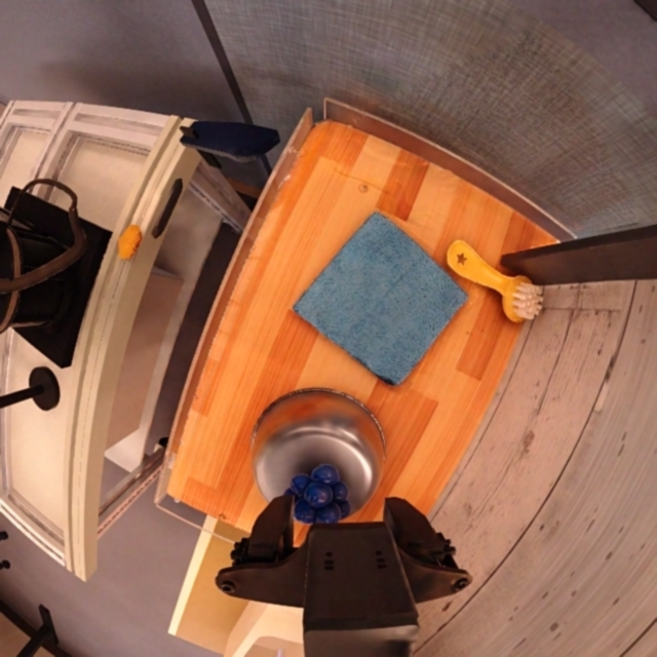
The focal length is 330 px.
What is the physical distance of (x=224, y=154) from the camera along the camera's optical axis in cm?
25.4

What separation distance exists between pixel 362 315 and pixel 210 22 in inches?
12.18

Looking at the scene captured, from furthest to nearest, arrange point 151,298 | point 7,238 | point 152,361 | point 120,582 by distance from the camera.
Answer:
point 120,582 > point 152,361 > point 151,298 > point 7,238

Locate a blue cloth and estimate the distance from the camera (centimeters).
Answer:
[377,314], 25.6 centimeters

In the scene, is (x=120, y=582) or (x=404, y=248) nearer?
(x=404, y=248)

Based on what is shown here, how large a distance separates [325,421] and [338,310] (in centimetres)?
8.6

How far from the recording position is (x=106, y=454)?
0.611 metres

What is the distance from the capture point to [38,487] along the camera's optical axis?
1.057 ft

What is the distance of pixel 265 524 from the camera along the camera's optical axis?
127 mm

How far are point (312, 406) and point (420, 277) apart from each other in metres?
0.132

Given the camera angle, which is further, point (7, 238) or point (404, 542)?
point (7, 238)

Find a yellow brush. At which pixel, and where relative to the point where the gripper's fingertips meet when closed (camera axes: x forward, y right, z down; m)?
(475, 271), offset (0.100, 0.122, -0.153)

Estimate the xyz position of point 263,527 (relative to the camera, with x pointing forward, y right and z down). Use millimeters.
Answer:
(124, -29, 88)

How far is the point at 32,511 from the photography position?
314 mm

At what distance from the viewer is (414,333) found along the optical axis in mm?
256

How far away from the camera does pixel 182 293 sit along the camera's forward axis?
0.591m

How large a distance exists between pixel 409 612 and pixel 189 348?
32.44 inches

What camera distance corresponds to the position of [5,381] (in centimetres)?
30.0

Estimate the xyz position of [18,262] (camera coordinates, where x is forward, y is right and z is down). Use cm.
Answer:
(16.8, -24.2, -5.2)
